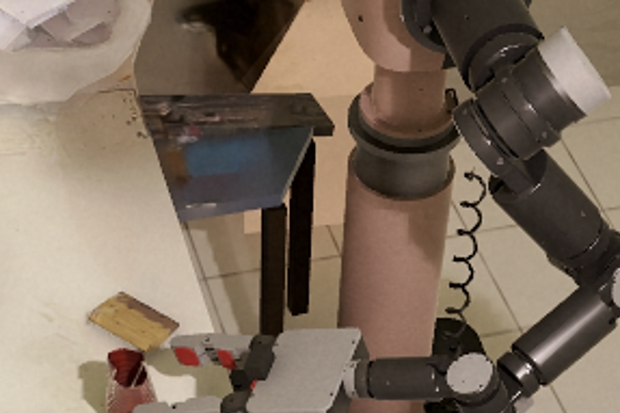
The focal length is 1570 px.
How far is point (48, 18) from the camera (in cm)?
247.7
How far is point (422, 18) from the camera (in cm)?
185.5
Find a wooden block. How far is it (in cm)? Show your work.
Pixel: (126, 323)
Edge pixels: (101, 303), (166, 340)
Size in pixels = sqrt((166 - 101)^2 + (340 - 303)^2) = 75 px
Actual size ≈ 10.8 cm
Distance from the camera = focal length * actual size / size in pixels = 1570 * 10.8 / 75 = 226.1 cm
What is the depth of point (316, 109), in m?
2.95
